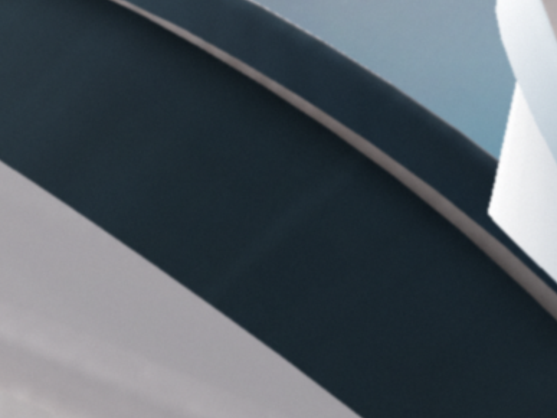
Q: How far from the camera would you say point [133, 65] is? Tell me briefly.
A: Depth: 971 mm.
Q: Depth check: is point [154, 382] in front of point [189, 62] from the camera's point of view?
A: Nope
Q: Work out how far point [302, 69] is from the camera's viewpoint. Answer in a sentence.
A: The camera is 967 mm from point [302, 69].
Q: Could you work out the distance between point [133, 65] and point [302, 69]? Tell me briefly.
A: Around 29 mm.
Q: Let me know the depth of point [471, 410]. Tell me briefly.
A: Estimated at 1029 mm.
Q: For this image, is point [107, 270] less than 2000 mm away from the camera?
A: Yep
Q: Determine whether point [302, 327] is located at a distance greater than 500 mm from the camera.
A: Yep
